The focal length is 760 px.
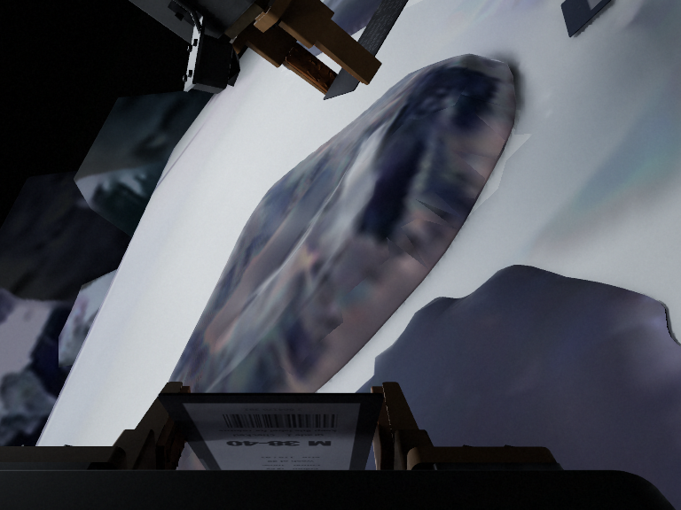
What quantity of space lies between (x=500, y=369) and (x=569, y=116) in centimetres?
18.5

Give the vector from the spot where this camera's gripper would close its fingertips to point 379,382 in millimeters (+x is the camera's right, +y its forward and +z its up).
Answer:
(38, 241, -34)

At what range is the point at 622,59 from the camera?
1.475 feet

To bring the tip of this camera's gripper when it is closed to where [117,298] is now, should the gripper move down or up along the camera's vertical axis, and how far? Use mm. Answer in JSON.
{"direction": "down", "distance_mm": 59}

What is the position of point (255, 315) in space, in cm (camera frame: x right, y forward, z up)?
(-6.7, 60.0, -4.8)

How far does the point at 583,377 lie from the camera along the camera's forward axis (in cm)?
30.8

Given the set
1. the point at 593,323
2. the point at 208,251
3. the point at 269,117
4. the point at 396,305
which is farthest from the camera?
the point at 269,117

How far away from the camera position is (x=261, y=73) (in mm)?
1873

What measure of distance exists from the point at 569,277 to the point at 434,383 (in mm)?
88

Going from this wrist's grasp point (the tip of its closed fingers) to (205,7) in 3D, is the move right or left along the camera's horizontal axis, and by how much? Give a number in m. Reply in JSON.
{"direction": "left", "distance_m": 0.052}

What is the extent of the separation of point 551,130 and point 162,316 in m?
0.82

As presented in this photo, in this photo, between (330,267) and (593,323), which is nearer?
(593,323)

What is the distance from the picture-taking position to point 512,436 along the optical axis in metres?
0.32

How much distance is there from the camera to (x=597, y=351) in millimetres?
311

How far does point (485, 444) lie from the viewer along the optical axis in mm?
334

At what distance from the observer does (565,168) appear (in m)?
0.43

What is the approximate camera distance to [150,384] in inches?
38.40

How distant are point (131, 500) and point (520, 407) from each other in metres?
0.24

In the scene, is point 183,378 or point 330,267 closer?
point 330,267

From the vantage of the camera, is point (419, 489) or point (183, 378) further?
point (183, 378)

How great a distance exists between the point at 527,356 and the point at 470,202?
17.3cm

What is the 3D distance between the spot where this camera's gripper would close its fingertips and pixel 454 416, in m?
0.18

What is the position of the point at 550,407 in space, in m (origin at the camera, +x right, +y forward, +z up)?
(0.086, 0.314, -0.062)

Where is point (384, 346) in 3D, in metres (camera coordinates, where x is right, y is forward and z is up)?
(0.028, 0.492, -0.059)

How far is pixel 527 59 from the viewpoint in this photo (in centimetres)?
56.5

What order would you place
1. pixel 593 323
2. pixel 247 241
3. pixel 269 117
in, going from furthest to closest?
pixel 269 117 → pixel 247 241 → pixel 593 323

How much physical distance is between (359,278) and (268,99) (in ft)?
3.55
